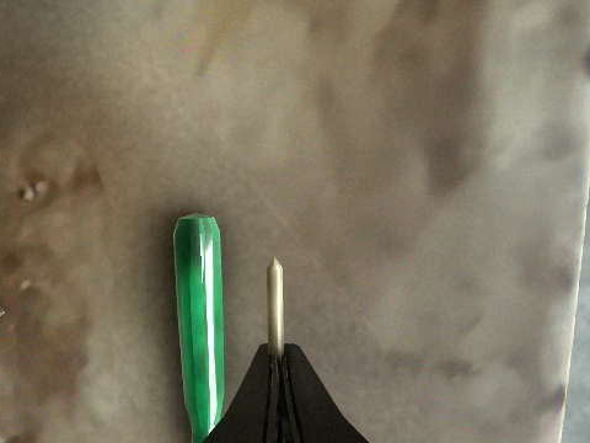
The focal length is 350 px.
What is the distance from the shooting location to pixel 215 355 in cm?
13.7

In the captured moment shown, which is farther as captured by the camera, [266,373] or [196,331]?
[196,331]

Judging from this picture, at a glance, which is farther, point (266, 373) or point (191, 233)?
point (191, 233)

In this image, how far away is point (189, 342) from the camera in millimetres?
135

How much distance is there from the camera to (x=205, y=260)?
13.4cm

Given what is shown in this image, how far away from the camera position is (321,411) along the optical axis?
0.06 meters

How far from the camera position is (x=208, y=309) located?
135 millimetres

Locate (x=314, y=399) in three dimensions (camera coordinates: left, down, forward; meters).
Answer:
(-0.003, 0.034, 0.067)

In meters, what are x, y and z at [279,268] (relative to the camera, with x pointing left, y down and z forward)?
(0.004, 0.012, 0.086)

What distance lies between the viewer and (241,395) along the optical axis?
67 mm

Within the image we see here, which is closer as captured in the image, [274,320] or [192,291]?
[274,320]

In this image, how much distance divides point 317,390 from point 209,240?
79mm

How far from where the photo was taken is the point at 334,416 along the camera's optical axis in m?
0.06

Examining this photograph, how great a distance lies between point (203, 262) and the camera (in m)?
0.13

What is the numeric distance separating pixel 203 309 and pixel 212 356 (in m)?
0.02

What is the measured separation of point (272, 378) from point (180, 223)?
0.259 ft

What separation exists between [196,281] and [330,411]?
83mm
